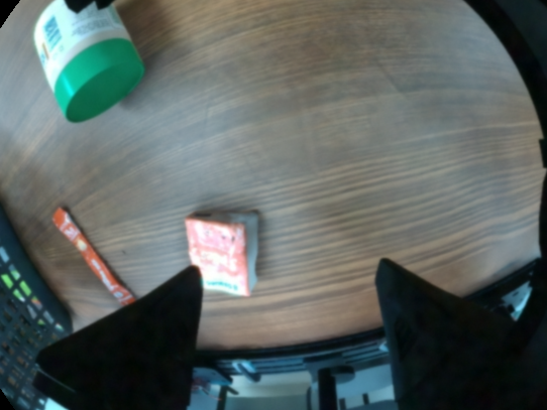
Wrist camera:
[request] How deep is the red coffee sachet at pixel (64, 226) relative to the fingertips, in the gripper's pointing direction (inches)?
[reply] About 3.2 inches, forward only.
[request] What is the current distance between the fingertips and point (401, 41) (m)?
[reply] Distance is 0.170 meters.
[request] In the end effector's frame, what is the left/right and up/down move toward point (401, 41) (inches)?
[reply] It's 3.1 inches right and 4.8 inches up in the gripper's frame.
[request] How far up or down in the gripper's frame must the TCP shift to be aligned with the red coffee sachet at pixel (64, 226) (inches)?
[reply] Go 1.2 inches down.
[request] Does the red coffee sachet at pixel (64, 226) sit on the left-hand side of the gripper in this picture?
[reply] yes
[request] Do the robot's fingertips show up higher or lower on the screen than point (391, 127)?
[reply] The robot's fingertips are lower in the image.
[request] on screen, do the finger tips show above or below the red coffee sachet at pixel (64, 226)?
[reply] In the photo, the finger tips are below the red coffee sachet at pixel (64, 226).
